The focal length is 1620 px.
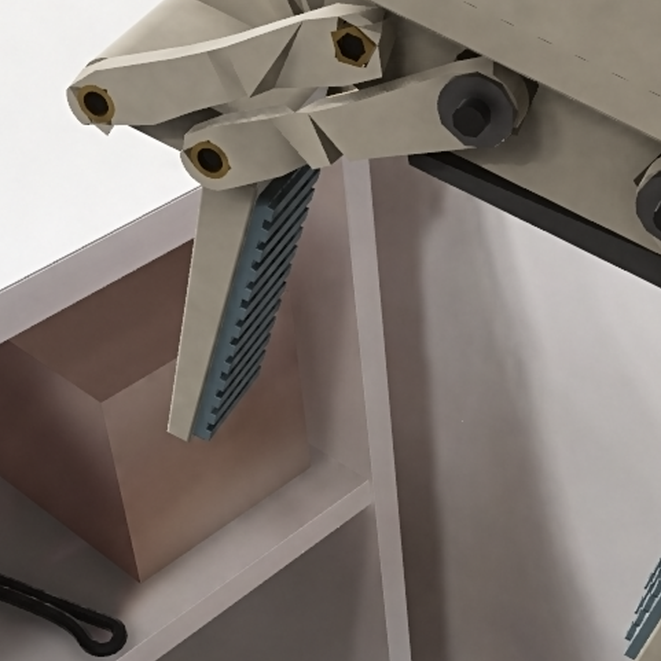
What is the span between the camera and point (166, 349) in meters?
0.733

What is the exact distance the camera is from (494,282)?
74.9 centimetres

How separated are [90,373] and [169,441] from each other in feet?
0.166

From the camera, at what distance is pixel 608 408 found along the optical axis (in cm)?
73.0

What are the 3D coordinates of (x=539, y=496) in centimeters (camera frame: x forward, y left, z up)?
(80.5, -10.4, -8.3)

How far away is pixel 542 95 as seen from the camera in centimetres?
20.7

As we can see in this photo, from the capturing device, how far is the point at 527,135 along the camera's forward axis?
0.211 metres

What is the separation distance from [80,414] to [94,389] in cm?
2.0

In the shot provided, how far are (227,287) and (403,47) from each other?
0.056 meters

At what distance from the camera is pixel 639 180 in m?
0.210

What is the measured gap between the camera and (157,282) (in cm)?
77.7

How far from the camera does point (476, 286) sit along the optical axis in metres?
0.760

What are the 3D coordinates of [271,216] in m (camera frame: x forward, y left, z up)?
(0.240, 0.009, 0.017)

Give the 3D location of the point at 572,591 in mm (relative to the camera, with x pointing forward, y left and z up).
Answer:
(824, -124, -134)

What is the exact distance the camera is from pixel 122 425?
72.1 centimetres
